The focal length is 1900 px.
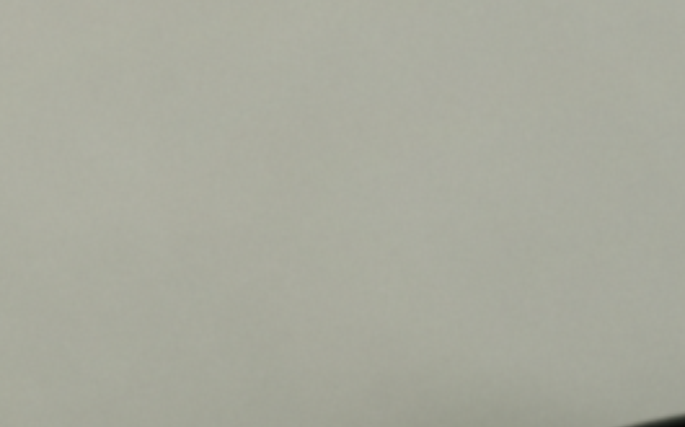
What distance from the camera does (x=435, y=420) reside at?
8.80 inches

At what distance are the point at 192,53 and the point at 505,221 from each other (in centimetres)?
4.2

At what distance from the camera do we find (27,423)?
0.733ft

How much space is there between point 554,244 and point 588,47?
0.024 m

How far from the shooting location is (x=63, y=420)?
8.80 inches

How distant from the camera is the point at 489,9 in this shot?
0.229 meters

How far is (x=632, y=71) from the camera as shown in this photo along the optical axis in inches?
8.97

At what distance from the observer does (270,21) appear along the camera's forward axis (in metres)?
0.228

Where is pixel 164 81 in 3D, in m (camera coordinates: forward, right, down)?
(0.228, -0.021, -0.016)

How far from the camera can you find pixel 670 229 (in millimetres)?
226

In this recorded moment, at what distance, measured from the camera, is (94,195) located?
0.226 m

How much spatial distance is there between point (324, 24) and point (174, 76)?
19 millimetres

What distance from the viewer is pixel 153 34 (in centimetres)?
22.8

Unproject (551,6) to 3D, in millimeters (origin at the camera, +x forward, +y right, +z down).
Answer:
(229, 25, -25)

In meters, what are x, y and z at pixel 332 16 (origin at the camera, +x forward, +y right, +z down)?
(0.228, -0.001, -0.023)
